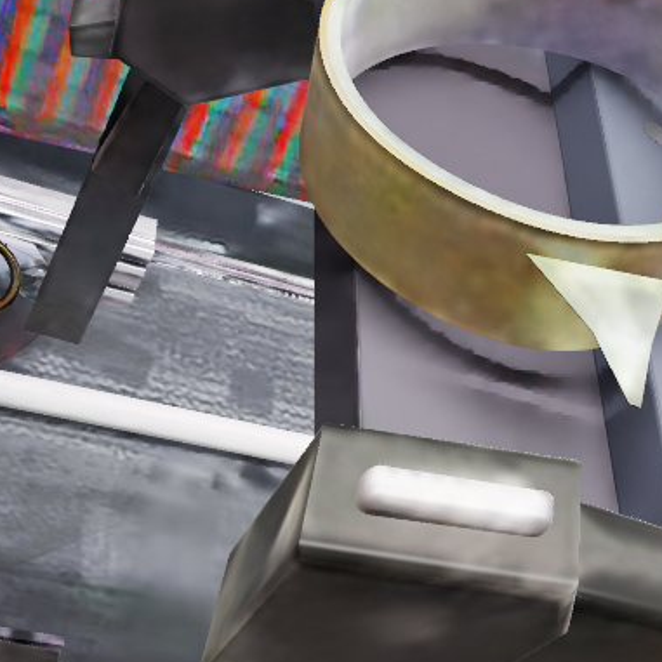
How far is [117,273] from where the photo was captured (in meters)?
1.320

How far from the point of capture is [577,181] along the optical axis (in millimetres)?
256

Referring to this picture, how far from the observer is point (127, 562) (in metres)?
1.172

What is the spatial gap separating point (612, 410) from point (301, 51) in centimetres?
17.2

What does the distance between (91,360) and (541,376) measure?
1.106 meters

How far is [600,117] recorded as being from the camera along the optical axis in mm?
257

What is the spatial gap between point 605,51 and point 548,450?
9.2 centimetres

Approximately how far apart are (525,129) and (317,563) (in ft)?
0.513

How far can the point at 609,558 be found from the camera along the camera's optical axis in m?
0.142

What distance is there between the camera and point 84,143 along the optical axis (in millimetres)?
1219

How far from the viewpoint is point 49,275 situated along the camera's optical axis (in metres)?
0.436

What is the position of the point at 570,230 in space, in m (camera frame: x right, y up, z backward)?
(0.034, 0.014, -0.194)

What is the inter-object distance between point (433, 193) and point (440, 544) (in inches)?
3.08

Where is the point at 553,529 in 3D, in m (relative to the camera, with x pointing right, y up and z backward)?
(0.023, -0.020, -0.137)

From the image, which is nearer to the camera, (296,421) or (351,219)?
(351,219)

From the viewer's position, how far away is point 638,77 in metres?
0.264

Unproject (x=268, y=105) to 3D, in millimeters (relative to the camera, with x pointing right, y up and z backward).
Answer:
(-54, 198, -1224)

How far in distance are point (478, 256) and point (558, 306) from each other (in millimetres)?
15

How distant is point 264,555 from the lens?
14.0 centimetres
